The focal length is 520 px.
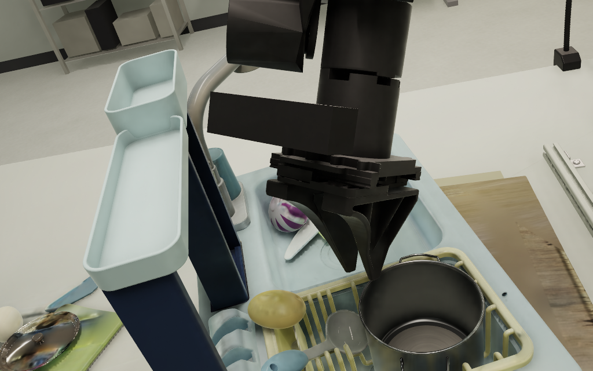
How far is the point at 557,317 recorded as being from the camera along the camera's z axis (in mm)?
489

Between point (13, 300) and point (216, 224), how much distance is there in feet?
1.519

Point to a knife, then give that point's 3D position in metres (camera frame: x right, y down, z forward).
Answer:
(297, 242), at (0.001, 0.067, 0.610)

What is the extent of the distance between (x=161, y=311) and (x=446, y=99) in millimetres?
776

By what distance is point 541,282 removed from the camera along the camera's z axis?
527 mm

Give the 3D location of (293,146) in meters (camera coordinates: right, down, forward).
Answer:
(-0.001, -0.021, 0.278)

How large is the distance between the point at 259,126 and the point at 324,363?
0.895 feet

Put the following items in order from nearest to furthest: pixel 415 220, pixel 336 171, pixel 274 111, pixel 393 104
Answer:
pixel 274 111, pixel 336 171, pixel 393 104, pixel 415 220

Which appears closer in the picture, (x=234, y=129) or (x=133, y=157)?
(x=234, y=129)

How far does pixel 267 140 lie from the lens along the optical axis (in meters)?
0.289

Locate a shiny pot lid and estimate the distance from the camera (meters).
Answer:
(20, 356), 0.610 meters

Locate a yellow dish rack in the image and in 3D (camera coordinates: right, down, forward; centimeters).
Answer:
[498,364], at (14.1, 12.4, 36.0)

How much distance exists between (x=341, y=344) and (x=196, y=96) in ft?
0.888

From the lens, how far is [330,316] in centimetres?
45.7

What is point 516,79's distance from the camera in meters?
0.927

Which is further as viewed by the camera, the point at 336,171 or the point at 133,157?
the point at 133,157

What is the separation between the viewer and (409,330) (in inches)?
18.48

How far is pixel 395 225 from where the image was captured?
1.325 feet

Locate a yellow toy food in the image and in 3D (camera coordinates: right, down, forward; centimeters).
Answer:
[286,308], at (-0.8, 9.8, 41.6)

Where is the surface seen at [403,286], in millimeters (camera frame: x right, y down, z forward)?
(94, 89, 453)

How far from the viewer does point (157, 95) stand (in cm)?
43.5
